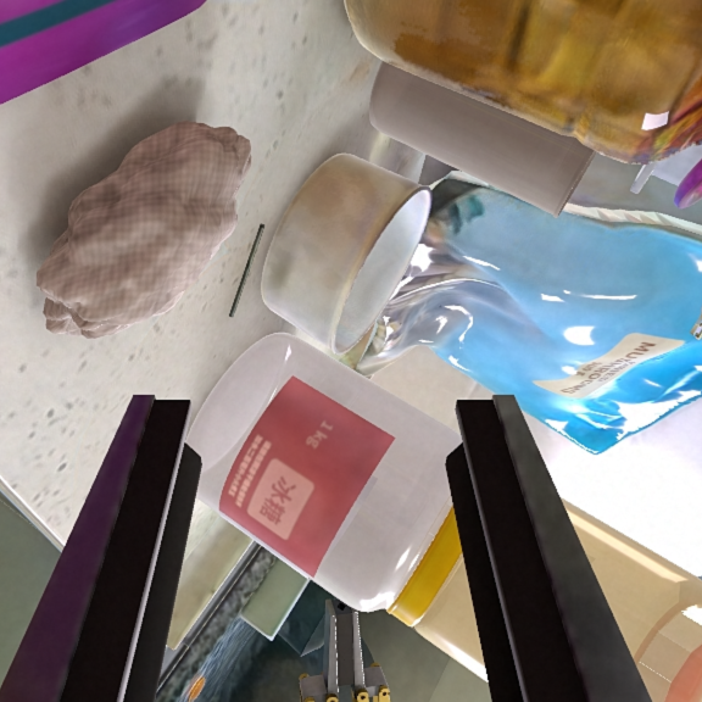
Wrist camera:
how far is the hand from the short beige cylinder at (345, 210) at the finger tips
(A) 18.7 in
(B) 4.7 in
(C) 9.3 in
(D) 2.3 in
C
Exercise: find the lateral displacement from the fingertips to the surface at (447, 226).
(A) left 3.5 in
(B) right 3.5 in
B
How far does the TCP still need to travel forward to reach the level of the surface at (447, 226)?
(A) 26.2 in
(B) 57.2 in
(C) 5.5 in
(D) 12.0 in
D
